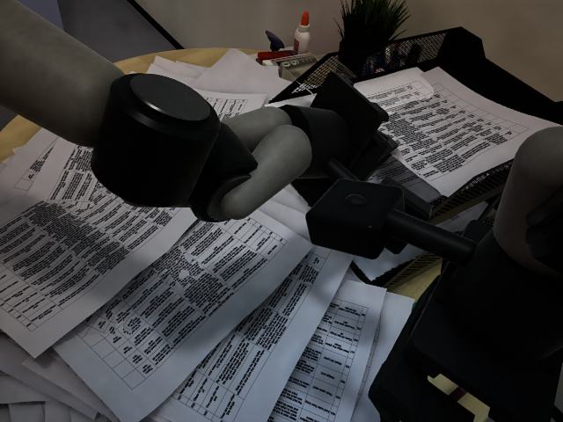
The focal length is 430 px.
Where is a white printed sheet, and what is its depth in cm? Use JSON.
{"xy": [241, 249], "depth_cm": 52.5}
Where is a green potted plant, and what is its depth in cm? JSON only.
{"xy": [360, 23], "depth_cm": 77.6}
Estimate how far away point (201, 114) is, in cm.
24.3
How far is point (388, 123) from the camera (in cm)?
55.4
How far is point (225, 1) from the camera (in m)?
1.317
